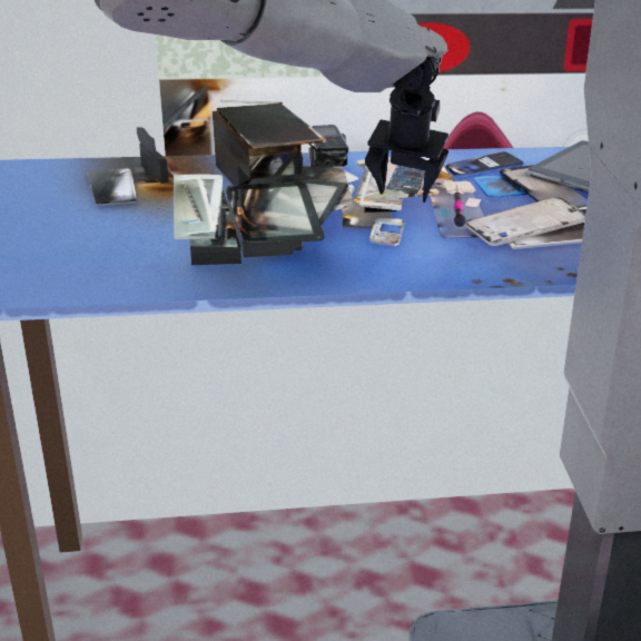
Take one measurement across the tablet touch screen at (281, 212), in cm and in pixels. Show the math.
Physical size ≈ 11.6 cm
Endpoints: (233, 215), (315, 210)
Size in pixels = √((315 − 233)² + (215 − 210)²) = 82 px
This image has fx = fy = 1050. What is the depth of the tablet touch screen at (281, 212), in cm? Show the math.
Distance from the camera = focal length × physical size / size in pixels = 1050 × 11.6 / 82 = 148.5 cm
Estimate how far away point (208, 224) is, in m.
1.444
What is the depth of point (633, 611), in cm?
132.8
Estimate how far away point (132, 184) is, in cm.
162.6
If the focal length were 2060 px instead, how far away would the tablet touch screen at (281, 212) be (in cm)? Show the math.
Distance from the camera = focal length × physical size / size in pixels = 2060 × 11.6 / 82 = 291.4 cm
